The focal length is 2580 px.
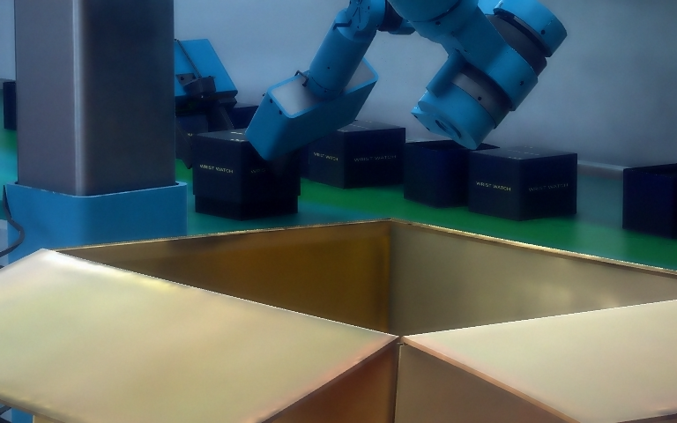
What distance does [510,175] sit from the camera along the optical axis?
9.908ft

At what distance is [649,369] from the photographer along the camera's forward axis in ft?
6.30

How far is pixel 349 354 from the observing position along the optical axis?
1925 millimetres

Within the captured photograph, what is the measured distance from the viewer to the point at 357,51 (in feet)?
9.29

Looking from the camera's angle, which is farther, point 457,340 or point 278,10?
point 278,10

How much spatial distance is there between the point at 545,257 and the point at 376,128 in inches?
36.57

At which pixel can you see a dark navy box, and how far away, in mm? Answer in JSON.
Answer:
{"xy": [508, 178], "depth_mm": 3024}

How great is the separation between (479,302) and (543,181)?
23.22 inches

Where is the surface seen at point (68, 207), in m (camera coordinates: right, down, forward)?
(-0.270, -0.004, 2.576)

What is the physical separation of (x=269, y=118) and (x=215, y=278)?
482mm

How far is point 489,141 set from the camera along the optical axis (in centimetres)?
355.4

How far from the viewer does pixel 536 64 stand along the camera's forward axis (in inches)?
99.36

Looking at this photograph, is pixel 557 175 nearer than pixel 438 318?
No

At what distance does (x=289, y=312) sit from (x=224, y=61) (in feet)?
6.49

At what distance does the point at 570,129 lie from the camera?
343.6cm

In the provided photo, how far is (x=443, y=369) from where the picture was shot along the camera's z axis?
6.421 ft

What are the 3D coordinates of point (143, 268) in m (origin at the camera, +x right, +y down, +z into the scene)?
(-0.180, 0.053, 2.384)

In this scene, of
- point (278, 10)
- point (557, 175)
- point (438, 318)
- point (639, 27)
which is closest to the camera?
point (438, 318)
